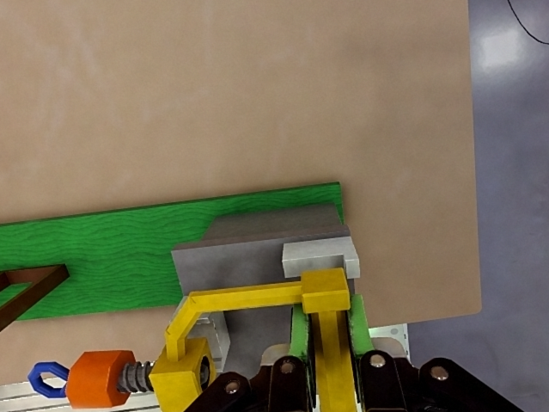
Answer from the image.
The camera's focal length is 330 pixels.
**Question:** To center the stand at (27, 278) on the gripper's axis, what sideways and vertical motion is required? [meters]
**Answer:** 0.272 m left, 0.063 m down

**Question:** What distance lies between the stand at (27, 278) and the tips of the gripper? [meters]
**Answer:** 0.304 m

